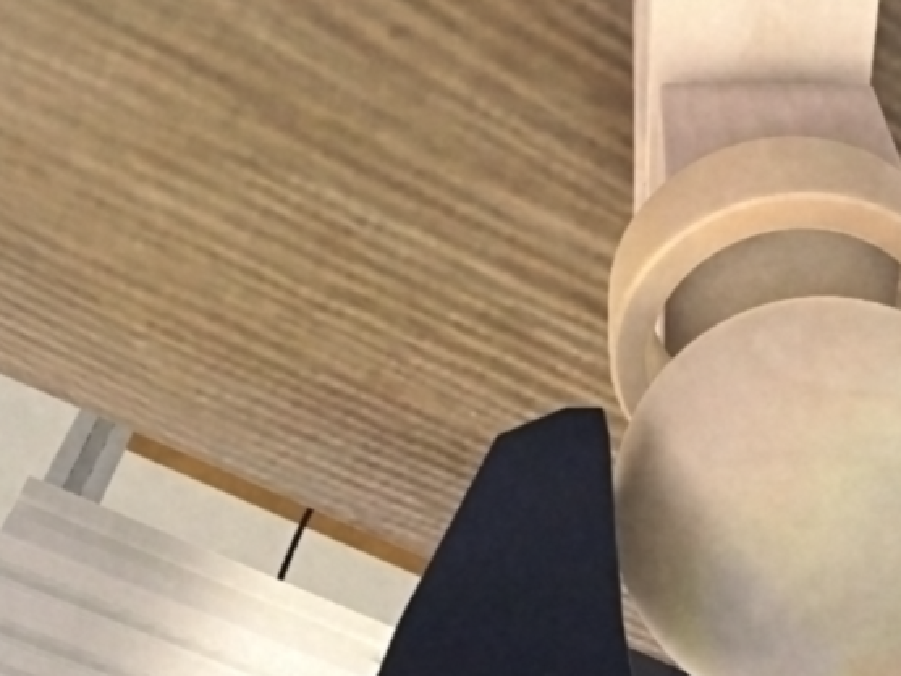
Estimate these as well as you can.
Do you know how far the fingertips are from the wooden ring at (680,233)? Answer in a sentence.
Answer: The distance from the fingertips to the wooden ring at (680,233) is 3.4 cm.
